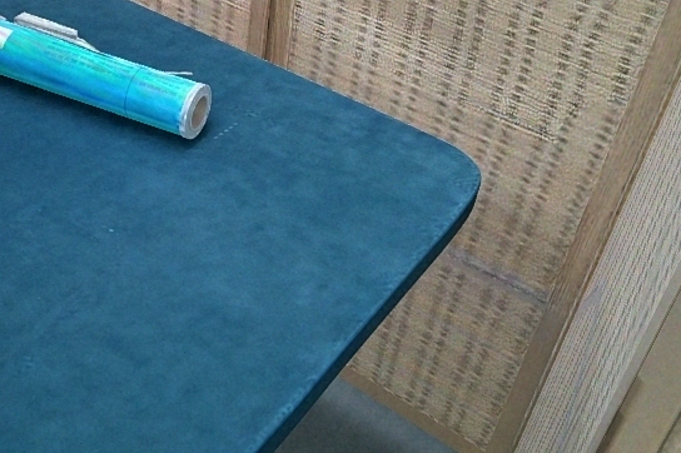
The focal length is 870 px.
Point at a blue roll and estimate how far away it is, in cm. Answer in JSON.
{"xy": [95, 81], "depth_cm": 71.0}
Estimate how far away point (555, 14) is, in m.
0.944
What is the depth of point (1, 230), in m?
0.607
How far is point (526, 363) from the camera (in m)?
1.180
